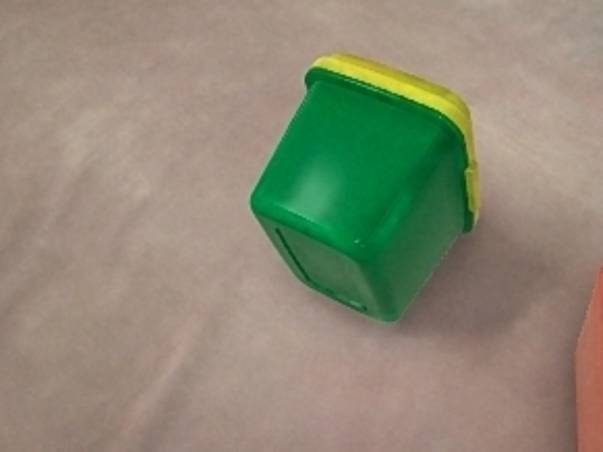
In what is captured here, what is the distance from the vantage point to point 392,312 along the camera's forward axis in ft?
1.007

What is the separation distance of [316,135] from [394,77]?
3.6 cm

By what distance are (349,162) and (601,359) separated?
110 millimetres

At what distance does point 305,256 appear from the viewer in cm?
30.3

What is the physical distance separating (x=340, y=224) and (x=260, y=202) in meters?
0.034

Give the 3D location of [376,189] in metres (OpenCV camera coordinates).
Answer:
(0.027, -0.013, 0.266)

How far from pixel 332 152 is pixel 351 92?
26 mm

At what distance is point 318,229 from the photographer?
26.7 cm

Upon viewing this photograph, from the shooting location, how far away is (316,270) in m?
0.313

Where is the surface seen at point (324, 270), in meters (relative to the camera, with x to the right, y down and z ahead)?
(0.010, 0.018, 0.306)

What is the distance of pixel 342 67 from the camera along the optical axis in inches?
11.32

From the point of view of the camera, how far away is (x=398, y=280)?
0.292m

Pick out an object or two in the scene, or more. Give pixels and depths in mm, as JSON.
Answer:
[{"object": "green yellow box", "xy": [359, 220], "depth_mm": 263}]

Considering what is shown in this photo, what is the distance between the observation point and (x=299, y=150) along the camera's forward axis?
0.282 m

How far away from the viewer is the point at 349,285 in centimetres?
30.4
